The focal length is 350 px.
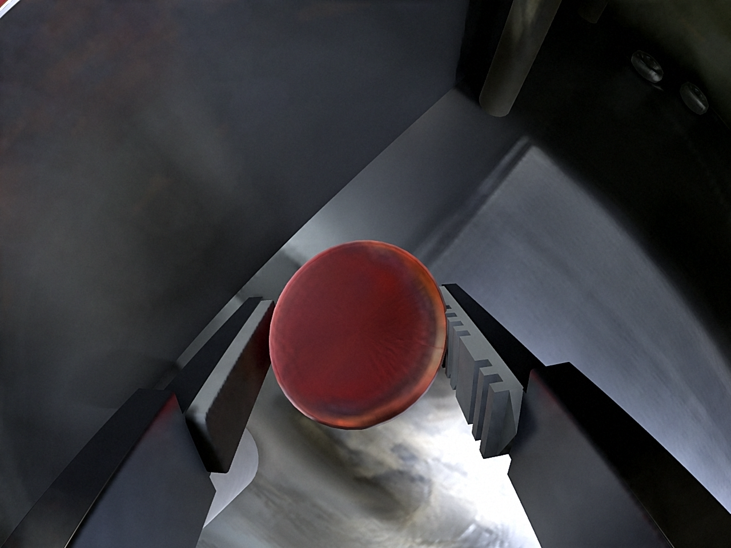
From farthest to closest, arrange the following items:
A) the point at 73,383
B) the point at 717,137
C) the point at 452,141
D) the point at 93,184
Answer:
the point at 717,137 → the point at 452,141 → the point at 73,383 → the point at 93,184

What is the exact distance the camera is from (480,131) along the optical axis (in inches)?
7.90

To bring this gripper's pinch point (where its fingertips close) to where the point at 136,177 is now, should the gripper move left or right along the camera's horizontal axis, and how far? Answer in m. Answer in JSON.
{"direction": "left", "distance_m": 0.062}

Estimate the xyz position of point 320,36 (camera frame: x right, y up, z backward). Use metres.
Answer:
(-0.015, 0.080, -0.097)

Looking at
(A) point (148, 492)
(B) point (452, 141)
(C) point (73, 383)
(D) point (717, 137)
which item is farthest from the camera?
(D) point (717, 137)

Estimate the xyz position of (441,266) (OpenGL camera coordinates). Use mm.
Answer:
(40, 4, -177)

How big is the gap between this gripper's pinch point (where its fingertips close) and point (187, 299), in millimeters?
96

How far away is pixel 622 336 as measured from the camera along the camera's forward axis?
0.166m

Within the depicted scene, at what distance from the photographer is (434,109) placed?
205mm

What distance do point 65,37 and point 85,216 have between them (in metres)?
0.049

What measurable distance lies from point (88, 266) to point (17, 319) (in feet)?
0.098

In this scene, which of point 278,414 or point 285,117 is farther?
point 278,414

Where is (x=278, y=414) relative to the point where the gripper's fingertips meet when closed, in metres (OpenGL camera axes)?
(-0.040, -0.059, -0.076)

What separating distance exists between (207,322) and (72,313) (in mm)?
82

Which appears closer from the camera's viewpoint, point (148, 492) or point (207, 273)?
point (148, 492)

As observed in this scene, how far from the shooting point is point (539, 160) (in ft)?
0.643

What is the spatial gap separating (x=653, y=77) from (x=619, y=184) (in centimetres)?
17.3

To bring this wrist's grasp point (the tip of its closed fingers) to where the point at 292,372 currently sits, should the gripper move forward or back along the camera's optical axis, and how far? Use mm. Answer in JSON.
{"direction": "back", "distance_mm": 21}

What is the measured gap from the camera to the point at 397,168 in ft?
0.631

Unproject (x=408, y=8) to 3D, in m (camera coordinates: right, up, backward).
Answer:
(0.018, 0.113, -0.116)

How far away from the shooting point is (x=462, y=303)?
0.222 feet

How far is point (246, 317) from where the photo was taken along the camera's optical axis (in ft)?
0.222

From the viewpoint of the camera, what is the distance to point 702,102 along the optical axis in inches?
8.13

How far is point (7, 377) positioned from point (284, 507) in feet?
0.451

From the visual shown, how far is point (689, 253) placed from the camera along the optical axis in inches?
7.11

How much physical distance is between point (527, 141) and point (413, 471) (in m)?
0.209

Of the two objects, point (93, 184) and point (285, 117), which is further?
point (285, 117)
